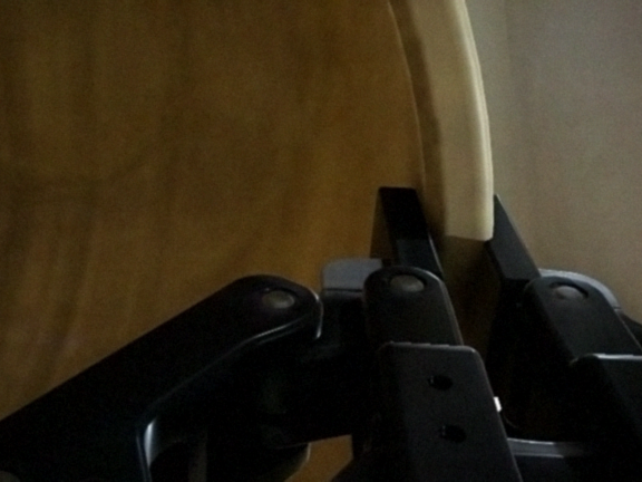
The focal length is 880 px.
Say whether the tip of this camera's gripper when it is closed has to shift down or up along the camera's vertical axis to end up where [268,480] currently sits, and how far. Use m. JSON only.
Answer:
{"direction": "down", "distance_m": 0.034}

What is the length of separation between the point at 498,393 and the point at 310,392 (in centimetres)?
3.3

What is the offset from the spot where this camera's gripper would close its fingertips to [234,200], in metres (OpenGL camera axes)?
(-0.048, 0.012, -0.097)

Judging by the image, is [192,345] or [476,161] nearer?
[192,345]

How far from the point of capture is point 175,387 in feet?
0.32

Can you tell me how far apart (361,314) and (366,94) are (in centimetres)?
9.3

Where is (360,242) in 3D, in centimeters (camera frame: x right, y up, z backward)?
(1.0, 0.0, -21.8)

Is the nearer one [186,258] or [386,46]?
[386,46]

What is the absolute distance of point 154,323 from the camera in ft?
0.93

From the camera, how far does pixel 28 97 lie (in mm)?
281

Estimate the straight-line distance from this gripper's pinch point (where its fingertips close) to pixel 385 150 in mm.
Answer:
35

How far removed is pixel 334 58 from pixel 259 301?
11.9 centimetres

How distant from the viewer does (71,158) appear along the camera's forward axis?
0.29 metres

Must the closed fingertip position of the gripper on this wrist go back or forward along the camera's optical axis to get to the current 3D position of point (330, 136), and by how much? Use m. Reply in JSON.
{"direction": "forward", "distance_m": 0.064}

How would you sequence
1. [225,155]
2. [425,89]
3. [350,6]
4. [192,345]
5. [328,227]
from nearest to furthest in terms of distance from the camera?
[192,345] → [425,89] → [350,6] → [328,227] → [225,155]

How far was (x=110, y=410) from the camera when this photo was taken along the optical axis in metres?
0.09

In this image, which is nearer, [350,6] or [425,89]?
[425,89]

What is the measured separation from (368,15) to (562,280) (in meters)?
0.08

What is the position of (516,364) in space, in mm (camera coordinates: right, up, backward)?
(28, -18, -128)

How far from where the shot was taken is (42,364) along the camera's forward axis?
0.29 m

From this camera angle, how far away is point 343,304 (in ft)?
0.42

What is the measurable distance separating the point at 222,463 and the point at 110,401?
0.03 m

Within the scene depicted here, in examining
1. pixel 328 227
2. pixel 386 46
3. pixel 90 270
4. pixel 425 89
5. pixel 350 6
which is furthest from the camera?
pixel 90 270

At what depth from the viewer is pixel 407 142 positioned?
17.2cm

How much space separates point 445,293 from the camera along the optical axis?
123 mm

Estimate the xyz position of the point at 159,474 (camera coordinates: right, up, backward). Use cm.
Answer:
(-2.0, -2.9, -10.7)

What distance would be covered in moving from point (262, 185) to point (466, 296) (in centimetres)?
12.0
